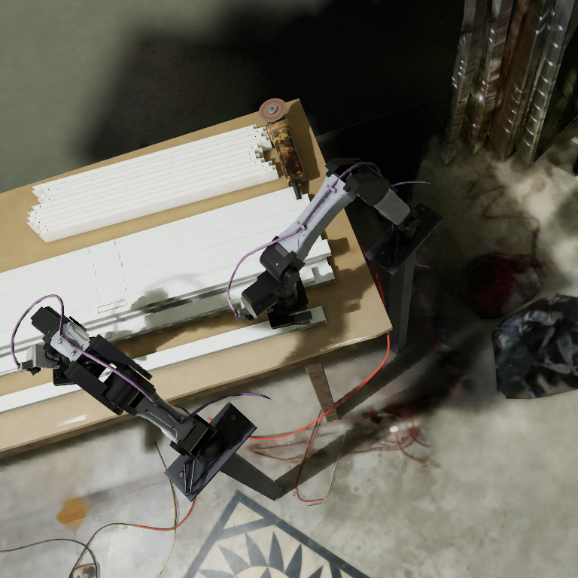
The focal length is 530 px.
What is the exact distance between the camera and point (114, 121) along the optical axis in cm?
239.4

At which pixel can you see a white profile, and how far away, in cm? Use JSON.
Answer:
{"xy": [44, 221], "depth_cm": 163.0}

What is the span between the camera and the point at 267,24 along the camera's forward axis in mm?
2174

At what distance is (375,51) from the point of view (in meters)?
2.42

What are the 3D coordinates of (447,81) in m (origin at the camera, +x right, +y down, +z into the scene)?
(0.809, -1.059, 2.691)

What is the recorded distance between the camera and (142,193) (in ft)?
5.31

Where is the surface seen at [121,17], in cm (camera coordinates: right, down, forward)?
(-63.6, -103.0, 200.1)

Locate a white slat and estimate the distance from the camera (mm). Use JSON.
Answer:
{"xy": [99, 284], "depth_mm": 1516}

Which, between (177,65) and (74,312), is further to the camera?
(177,65)

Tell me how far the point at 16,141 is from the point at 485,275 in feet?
7.01

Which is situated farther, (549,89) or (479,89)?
(479,89)

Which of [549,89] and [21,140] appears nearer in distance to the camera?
[549,89]

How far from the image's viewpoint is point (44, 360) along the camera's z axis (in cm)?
123.5

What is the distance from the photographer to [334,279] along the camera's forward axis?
142.0 cm

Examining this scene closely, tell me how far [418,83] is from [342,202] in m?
1.88

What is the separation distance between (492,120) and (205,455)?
210.3 centimetres

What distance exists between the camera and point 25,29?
1950 mm

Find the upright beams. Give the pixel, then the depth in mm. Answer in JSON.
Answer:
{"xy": [487, 99], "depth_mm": 2290}

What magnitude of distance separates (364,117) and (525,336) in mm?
1392

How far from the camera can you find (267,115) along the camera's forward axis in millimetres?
1620
